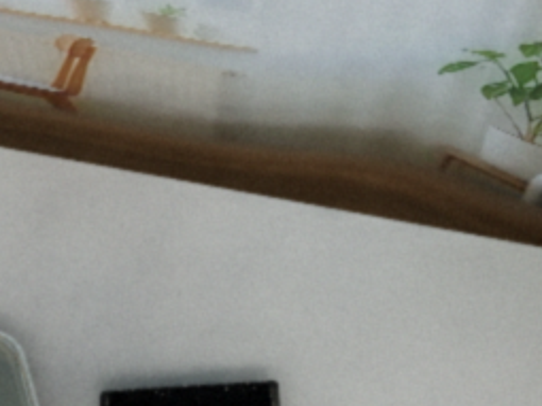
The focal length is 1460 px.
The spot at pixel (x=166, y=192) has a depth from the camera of 1.30 m.
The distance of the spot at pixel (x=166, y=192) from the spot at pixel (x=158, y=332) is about 0.13 m.
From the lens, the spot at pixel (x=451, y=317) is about 1.25 m away.
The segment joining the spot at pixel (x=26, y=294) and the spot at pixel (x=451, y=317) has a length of 0.37 m.
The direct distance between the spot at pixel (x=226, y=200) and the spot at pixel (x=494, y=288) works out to 0.25 m.
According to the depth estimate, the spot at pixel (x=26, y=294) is 1.26 m from the camera.
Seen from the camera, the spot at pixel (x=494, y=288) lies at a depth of 1.27 m.
